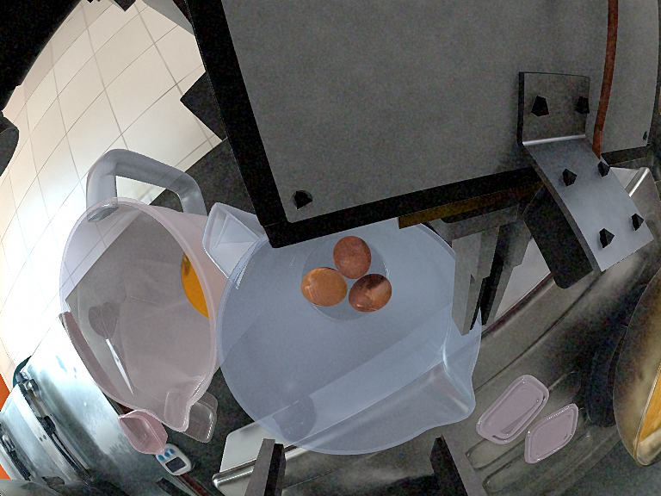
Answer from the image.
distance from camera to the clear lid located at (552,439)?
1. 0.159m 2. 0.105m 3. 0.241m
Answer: 3. 0.241m
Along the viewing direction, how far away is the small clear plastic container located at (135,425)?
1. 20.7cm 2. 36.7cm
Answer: 2. 36.7cm
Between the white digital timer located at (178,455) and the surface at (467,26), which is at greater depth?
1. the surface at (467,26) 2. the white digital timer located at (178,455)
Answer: 2. the white digital timer located at (178,455)
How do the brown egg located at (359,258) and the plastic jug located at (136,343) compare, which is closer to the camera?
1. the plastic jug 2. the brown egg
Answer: 1. the plastic jug
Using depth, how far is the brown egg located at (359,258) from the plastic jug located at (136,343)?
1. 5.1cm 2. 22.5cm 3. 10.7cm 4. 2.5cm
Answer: 2. 22.5cm
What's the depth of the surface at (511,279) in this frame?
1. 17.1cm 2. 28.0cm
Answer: 2. 28.0cm
